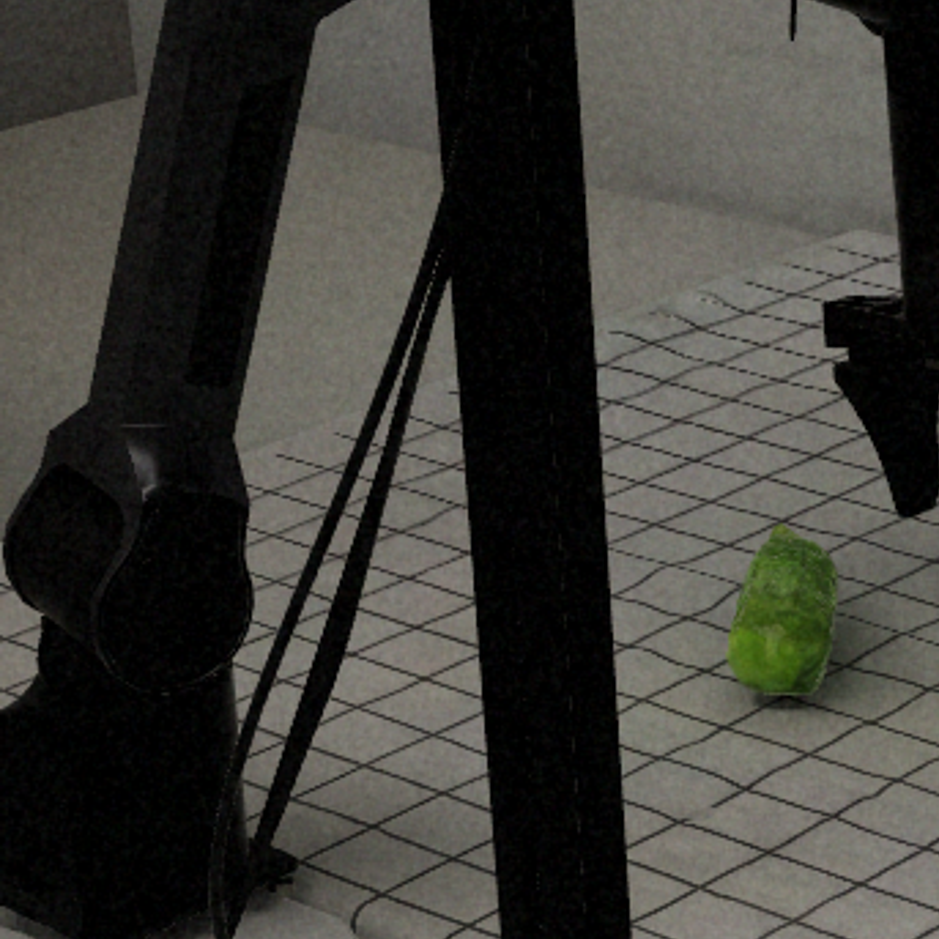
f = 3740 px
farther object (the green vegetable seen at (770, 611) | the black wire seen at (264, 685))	The green vegetable
